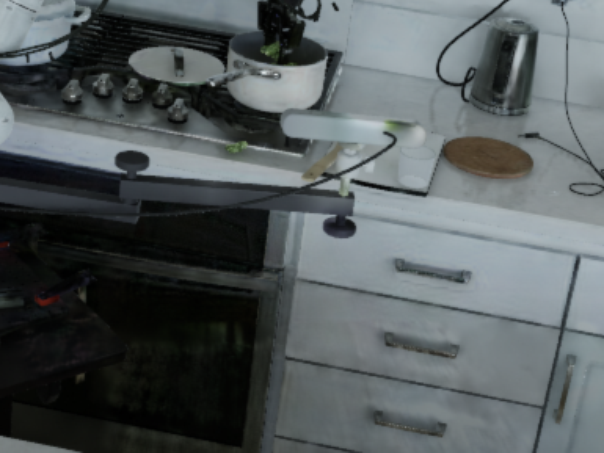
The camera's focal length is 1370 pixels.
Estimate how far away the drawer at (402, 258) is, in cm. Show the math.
True size ≈ 52.8 cm
Endpoints: (301, 240), (569, 290)
Size in the image = sqrt((569 - 301)^2 + (290 - 240)^2) = 273 px
Distance from the camera = focal length * true size / size in the image = 1370 * 52.8 / 273 = 265.0 cm
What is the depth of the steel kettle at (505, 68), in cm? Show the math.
True size ≈ 19.7 cm
Endpoints: (499, 107), (514, 19)
Size in the image = sqrt((514 - 499)^2 + (107 - 19)^2) = 89 px
Distance from the camera = focal length * true size / size in the image = 1370 * 19.7 / 89 = 303.2 cm
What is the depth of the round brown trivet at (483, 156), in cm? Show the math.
True size ≈ 18.1 cm
Endpoints: (444, 150), (533, 165)
Size in the image = sqrt((533 - 444)^2 + (165 - 150)^2) = 90 px
Distance from the camera = focal length * true size / size in the image = 1370 * 18.1 / 90 = 275.5 cm
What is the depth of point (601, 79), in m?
3.10
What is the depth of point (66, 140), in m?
2.67
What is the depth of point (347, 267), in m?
2.70
